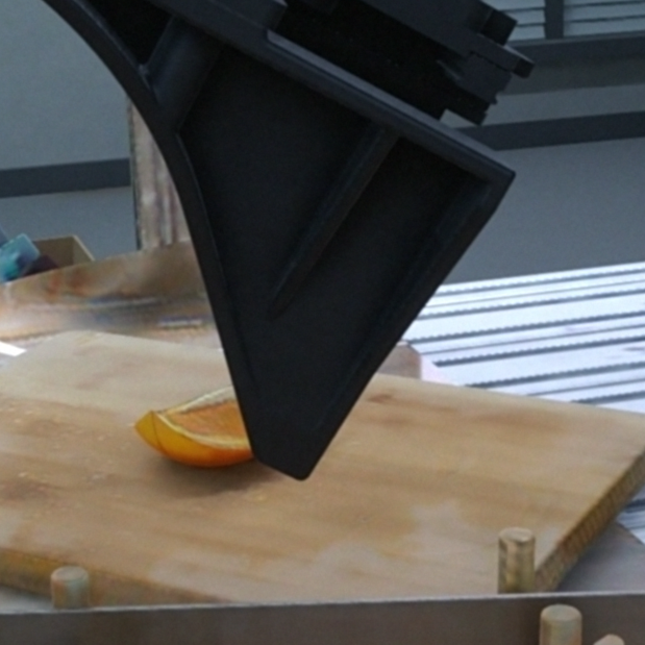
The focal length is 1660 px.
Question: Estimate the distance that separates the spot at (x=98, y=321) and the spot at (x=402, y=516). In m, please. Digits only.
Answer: 0.301

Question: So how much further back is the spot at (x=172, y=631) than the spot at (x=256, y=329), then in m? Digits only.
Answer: 0.079

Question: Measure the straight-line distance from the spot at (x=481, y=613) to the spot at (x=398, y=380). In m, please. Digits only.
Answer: 0.393

